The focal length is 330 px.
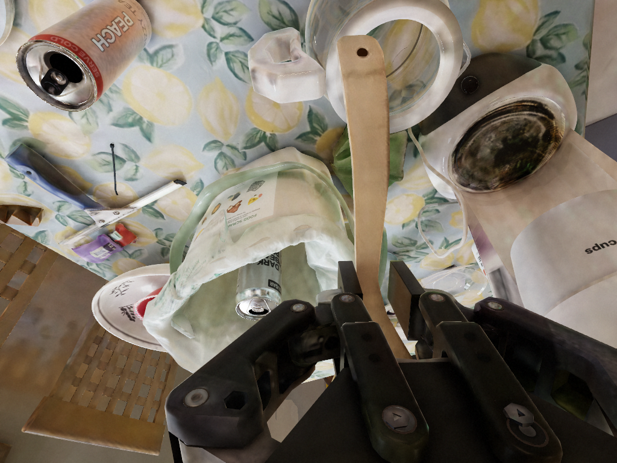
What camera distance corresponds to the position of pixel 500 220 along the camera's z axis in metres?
0.461

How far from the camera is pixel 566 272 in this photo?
0.266 m

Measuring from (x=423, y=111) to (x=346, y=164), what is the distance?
0.167 meters

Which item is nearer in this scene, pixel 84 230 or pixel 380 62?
pixel 380 62

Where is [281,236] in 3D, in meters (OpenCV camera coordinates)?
(-0.027, 0.004, 0.328)

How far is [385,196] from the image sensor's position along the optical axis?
0.175m

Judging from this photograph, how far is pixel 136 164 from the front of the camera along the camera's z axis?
49.7 centimetres

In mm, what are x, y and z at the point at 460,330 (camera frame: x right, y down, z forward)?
(45, 29, 98)

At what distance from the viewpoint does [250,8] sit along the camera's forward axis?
0.362m

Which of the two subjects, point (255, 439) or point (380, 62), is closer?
point (255, 439)

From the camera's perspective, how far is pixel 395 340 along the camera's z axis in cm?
16.7

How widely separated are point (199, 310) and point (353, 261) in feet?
0.823

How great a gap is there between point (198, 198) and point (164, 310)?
0.483 ft

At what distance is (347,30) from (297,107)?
191 mm

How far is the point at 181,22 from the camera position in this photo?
368mm

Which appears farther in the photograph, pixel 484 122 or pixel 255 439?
pixel 484 122

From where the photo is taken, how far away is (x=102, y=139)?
46.5cm
